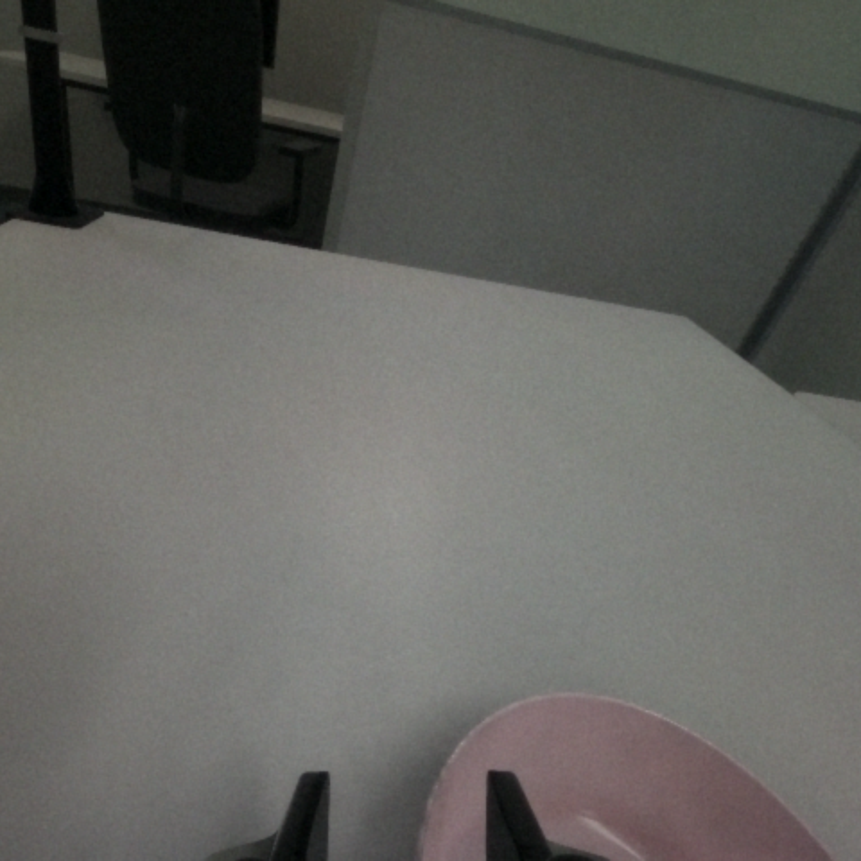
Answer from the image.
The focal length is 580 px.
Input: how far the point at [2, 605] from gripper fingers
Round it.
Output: 17 cm
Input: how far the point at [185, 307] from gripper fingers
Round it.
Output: 43 cm
